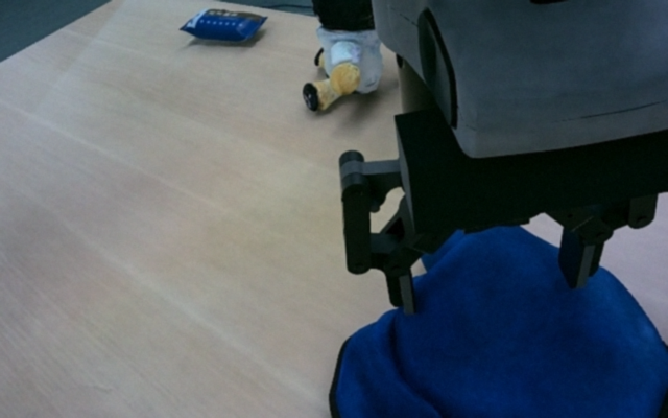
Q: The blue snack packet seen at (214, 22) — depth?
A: Looking through the camera, the blue snack packet seen at (214, 22) is about 0.743 meters away.
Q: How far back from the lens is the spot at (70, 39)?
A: The depth of the spot at (70, 39) is 0.882 meters.
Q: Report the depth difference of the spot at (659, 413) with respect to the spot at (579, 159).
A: Along the depth axis, the spot at (659, 413) lies beyond the spot at (579, 159) by 0.145 meters.
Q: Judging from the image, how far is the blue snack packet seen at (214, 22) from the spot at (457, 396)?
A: Measured point to point, the blue snack packet seen at (214, 22) and the spot at (457, 396) are 0.630 meters apart.
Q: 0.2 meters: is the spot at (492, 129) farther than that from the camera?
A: Nope.
